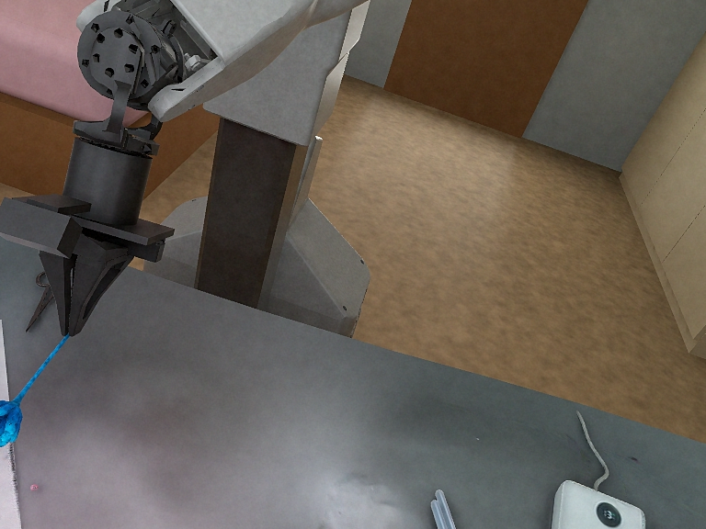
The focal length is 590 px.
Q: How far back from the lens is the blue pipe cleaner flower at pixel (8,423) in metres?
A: 0.39
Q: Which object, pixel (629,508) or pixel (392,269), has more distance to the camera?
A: pixel (392,269)
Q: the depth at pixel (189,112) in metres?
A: 2.10
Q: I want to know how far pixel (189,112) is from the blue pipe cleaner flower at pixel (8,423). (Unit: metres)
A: 1.86
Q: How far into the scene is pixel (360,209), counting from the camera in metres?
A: 2.31
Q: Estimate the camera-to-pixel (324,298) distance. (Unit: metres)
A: 1.23
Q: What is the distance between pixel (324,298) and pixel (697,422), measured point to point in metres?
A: 1.37
